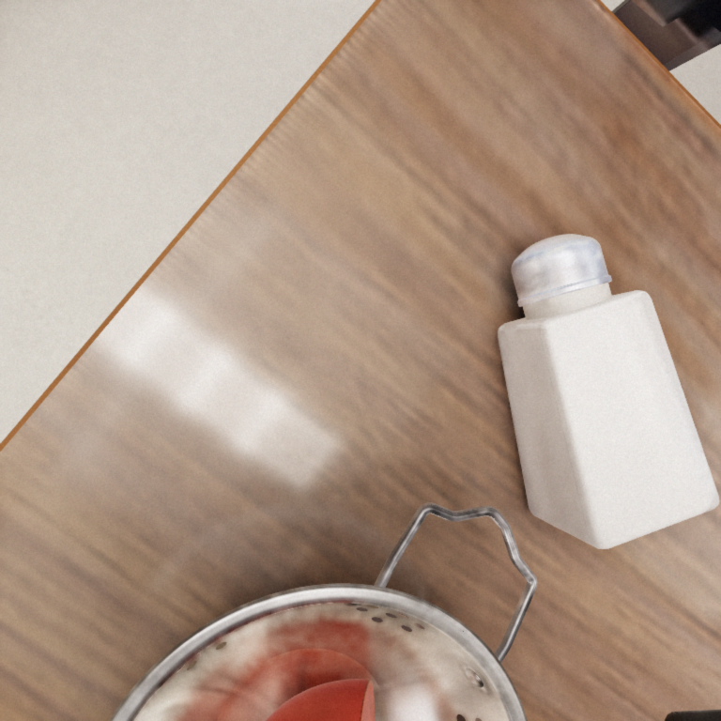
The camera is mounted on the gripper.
The depth of the surface at (639, 553) exceeds that of the surface at (268, 242) by 0.03m.
Measured from the camera, the white salt shaker at (580, 420) is 0.15m away.
In this image, the depth of the surface at (441, 420) is roughly 0.18m.
Between the surface at (441, 420) and the white salt shaker at (580, 420), the distance is 0.04m.
The estimated distance from the surface at (639, 553) to the surface at (268, 242) is 0.14m.
